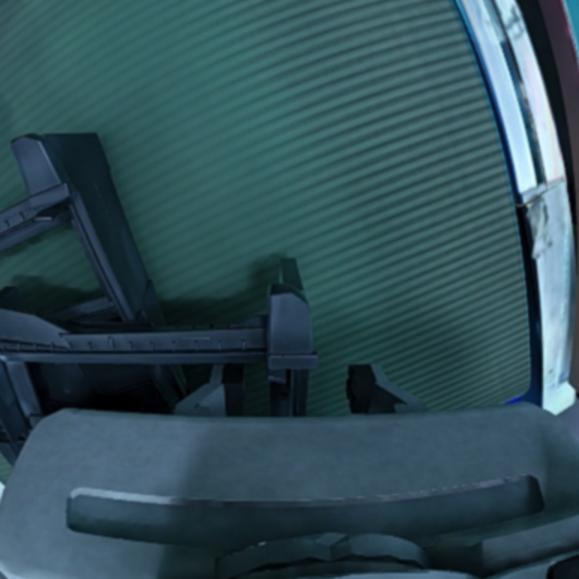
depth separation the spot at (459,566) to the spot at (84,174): 8.4 cm.
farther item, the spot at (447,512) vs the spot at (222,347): The spot at (222,347).
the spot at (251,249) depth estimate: 21.5 cm.
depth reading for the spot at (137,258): 20.2 cm.
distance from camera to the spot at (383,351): 24.7 cm.
